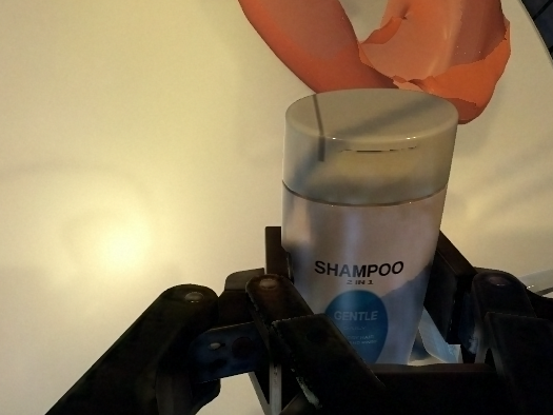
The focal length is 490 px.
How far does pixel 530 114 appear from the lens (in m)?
0.403

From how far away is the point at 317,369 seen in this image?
0.281 ft

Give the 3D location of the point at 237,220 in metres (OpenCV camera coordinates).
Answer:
(-0.030, 0.010, 0.384)

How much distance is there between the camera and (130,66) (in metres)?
0.391

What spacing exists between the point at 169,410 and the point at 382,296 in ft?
0.234

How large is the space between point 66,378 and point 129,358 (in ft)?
1.042

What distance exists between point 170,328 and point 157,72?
0.326 m

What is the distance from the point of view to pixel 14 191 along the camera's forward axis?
37.7 cm

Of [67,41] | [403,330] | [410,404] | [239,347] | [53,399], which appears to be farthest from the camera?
[67,41]

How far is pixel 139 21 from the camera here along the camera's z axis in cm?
39.5

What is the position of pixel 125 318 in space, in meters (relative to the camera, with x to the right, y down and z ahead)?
(-0.115, 0.085, 0.372)

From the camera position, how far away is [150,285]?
375 mm

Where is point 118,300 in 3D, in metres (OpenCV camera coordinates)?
(-0.121, 0.071, 0.373)

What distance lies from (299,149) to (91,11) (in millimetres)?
344

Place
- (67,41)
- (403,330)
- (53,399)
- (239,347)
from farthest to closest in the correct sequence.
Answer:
(67,41), (53,399), (403,330), (239,347)

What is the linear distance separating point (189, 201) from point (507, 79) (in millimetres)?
275

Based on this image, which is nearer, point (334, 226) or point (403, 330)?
point (334, 226)

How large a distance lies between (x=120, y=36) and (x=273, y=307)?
347mm

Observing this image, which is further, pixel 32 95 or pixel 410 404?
pixel 32 95

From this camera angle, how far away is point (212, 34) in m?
0.397

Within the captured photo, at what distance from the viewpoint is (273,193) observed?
38.7cm

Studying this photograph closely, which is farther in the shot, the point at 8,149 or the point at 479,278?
the point at 8,149

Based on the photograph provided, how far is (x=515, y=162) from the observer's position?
0.399 metres
